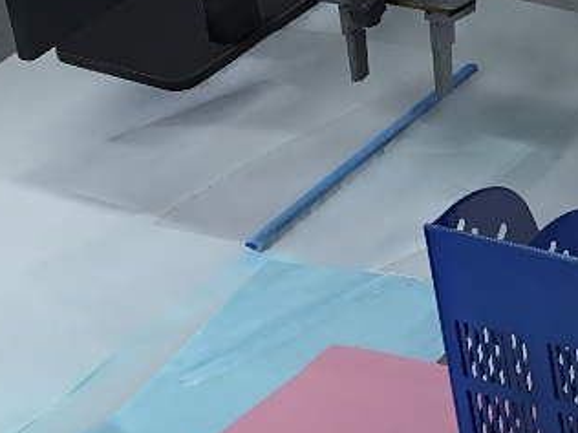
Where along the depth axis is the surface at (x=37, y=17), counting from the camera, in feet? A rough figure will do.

around 14 ft

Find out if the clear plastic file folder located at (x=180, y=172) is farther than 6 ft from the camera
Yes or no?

yes

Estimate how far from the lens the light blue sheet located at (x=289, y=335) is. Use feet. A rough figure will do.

around 13 ft

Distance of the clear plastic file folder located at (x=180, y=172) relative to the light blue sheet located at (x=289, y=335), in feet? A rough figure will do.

around 1 ft

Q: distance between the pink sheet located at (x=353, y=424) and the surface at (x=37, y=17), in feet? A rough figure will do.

around 2 ft

